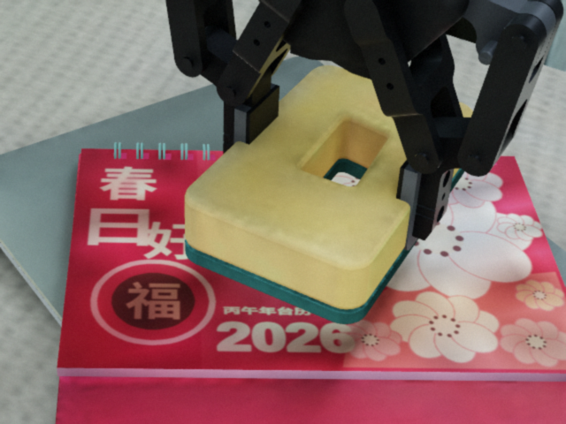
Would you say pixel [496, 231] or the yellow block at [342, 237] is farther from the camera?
pixel [496, 231]
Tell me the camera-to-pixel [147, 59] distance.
25.8 inches
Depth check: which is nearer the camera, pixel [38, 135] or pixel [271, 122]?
pixel [271, 122]
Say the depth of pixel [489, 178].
21.4 inches
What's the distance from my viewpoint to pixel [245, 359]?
17.5 inches
